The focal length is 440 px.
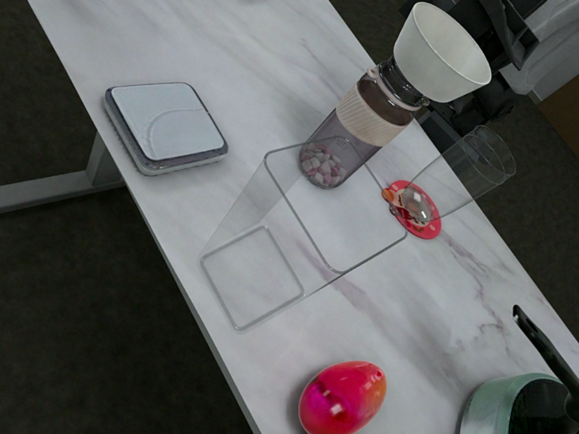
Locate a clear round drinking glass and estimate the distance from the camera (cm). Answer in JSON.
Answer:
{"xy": [476, 177], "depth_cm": 60.6}

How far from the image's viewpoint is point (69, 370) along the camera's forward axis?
98.8cm

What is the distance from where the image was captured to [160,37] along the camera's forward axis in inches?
24.14

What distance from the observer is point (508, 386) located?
536 millimetres

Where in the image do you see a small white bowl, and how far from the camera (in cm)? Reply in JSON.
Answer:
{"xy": [443, 74], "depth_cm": 44.8}

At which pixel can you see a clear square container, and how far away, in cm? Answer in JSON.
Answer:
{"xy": [307, 198], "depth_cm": 48.4}

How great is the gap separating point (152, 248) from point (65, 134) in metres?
0.43

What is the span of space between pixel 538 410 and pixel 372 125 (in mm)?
403

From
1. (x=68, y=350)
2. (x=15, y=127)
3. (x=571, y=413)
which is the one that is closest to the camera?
(x=571, y=413)

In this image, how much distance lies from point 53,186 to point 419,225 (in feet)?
3.10

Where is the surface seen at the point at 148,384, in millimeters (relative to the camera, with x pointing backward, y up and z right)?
(-1059, -408, -342)

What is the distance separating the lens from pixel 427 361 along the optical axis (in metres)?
0.57

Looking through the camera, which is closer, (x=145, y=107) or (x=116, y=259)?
(x=145, y=107)

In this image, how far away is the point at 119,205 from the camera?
49.19 inches

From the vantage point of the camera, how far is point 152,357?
109.3cm

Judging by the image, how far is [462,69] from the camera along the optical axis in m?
0.52

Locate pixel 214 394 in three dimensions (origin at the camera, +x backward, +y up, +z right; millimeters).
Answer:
(-1126, -460, -194)

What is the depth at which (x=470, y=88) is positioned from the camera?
1.521ft

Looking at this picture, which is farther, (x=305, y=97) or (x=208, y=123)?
(x=305, y=97)

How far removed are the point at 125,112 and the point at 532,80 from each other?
2.423ft
